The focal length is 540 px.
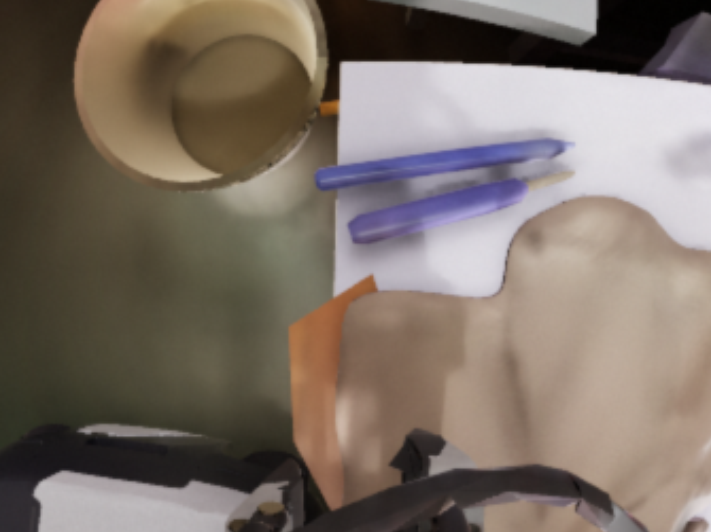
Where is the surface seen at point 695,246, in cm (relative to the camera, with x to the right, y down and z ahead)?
(15.5, -0.8, 21.2)

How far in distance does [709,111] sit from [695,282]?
0.265 ft

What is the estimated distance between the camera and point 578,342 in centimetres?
21.0

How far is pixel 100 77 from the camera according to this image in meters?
0.68

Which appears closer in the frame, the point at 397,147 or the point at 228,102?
the point at 397,147

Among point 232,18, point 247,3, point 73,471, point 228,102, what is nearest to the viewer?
point 73,471

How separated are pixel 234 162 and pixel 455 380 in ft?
2.71

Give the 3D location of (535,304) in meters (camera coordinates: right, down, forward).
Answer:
(0.073, 0.016, 0.209)

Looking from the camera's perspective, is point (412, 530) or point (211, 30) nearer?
point (412, 530)

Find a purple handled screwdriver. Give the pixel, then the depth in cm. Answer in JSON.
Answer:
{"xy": [366, 225], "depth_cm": 20.0}

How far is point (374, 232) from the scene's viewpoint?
200 millimetres

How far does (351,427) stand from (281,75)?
0.85 metres

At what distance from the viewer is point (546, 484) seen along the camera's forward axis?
7.3 cm

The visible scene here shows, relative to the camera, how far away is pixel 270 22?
84.7cm

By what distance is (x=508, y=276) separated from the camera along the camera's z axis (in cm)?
20.9

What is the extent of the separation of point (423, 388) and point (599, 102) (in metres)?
0.14

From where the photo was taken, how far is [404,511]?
0.06m

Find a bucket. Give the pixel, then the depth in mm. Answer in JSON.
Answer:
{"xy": [217, 102], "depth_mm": 946}

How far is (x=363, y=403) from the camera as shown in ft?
0.70

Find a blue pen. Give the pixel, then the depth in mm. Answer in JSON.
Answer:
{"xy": [412, 170], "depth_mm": 197}
